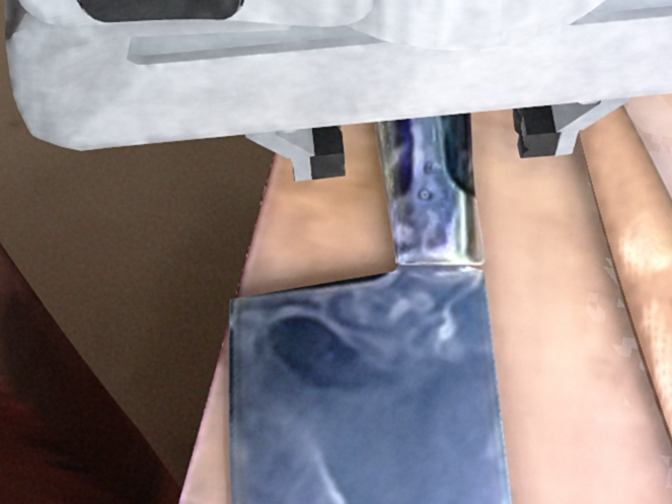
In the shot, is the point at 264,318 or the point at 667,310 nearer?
the point at 667,310

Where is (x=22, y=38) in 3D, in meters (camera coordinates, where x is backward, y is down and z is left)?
(-0.275, -0.043, 0.063)

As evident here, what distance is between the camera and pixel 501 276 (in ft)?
1.328

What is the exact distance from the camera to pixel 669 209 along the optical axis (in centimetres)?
38.6

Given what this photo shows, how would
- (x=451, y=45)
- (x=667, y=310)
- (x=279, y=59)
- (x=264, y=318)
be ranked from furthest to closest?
1. (x=264, y=318)
2. (x=667, y=310)
3. (x=279, y=59)
4. (x=451, y=45)

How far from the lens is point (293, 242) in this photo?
41.1 cm

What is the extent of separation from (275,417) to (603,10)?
152mm

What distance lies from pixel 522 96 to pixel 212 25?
0.091 meters

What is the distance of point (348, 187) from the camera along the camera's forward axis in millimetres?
418

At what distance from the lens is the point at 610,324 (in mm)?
398

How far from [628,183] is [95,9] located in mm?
189

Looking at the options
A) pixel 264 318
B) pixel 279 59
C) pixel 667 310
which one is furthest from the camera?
pixel 264 318

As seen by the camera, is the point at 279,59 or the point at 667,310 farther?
the point at 667,310

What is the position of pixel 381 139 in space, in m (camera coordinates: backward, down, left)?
(-0.409, -0.034, -0.014)

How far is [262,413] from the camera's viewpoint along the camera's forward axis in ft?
1.263

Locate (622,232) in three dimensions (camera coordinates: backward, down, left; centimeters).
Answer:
(-38.5, -0.5, -8.2)

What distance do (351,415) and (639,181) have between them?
107 millimetres

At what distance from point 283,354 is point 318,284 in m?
0.023

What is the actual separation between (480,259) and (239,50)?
0.406ft

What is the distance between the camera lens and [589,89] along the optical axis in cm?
32.8

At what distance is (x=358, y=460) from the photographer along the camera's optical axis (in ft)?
1.243

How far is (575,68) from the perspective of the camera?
318mm

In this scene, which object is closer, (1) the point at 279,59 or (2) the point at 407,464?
(1) the point at 279,59
